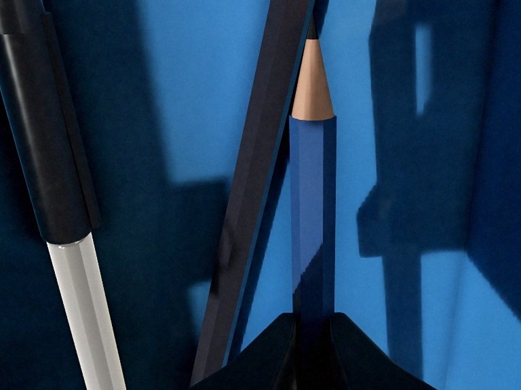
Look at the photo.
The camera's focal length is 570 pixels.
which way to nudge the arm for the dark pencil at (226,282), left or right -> Pretty sure it's left.
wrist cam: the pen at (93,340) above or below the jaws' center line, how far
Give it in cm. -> It's 0.5 cm down.
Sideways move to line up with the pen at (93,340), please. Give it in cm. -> Probably 4.7 cm to the left.
